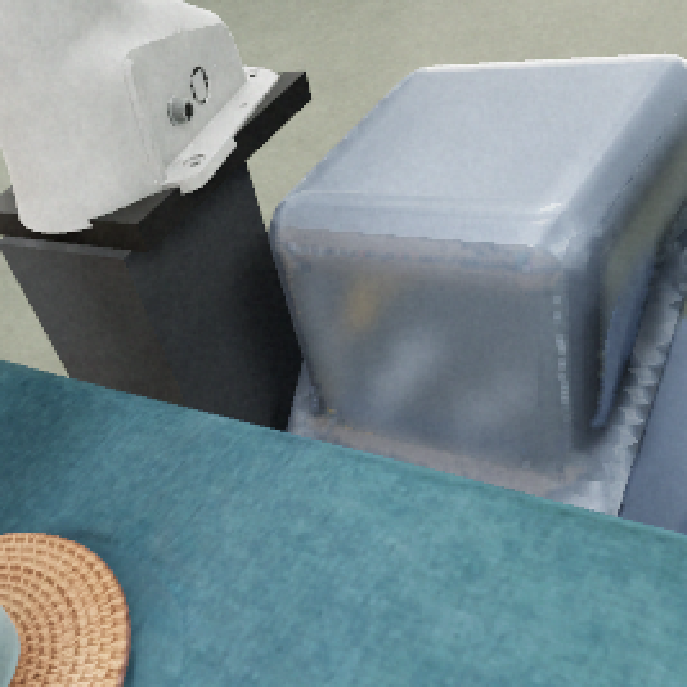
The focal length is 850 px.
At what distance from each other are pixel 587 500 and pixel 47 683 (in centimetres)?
36.1

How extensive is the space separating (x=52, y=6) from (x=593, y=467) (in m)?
0.423

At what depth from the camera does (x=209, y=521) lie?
35.6cm

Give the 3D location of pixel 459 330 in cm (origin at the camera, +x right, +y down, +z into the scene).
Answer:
(6.4, -0.4, 51.6)

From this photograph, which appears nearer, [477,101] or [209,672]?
[209,672]

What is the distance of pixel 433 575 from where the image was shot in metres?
0.310

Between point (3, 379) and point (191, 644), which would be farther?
point (3, 379)

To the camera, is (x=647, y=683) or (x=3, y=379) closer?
(x=647, y=683)

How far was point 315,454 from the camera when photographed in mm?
377

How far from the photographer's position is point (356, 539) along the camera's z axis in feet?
1.088

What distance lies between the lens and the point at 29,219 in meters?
0.603

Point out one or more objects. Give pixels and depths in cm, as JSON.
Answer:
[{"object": "coaster", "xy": [60, 629], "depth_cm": 31.4}]

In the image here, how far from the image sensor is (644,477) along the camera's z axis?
570 mm

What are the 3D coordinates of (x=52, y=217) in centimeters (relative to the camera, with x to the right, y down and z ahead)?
(-20.0, -8.5, 58.7)

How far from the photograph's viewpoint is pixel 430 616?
0.296 m

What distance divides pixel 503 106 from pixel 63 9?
0.269 metres

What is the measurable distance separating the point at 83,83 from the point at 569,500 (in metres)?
0.396

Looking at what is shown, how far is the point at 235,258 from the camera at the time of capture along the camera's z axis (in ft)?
2.200
